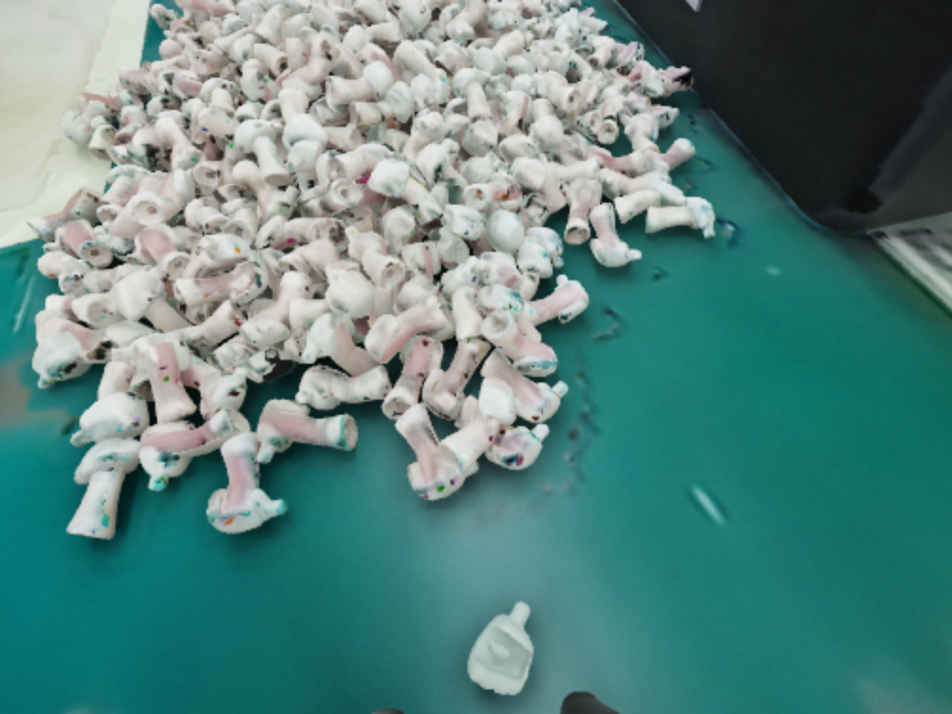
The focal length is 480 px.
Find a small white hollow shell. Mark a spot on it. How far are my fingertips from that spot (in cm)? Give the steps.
Where the fingertips would meet: at (488, 708), depth ≈ 7.2 cm
Small white hollow shell: at (506, 658), depth ≈ 9.3 cm
Ahead = object depth − fingertip depth = 9.3 − 7.2 = 2.1 cm
Right of the fingertips ≈ 0.2 cm
Down from the fingertips ≈ 0.8 cm
Total distance = √(ahead² + right² + down²) = √(2.1² + 0.2² + 0.8²) = 2.3 cm
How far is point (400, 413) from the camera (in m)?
0.12
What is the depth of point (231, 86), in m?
0.17
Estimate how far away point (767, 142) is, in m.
0.18
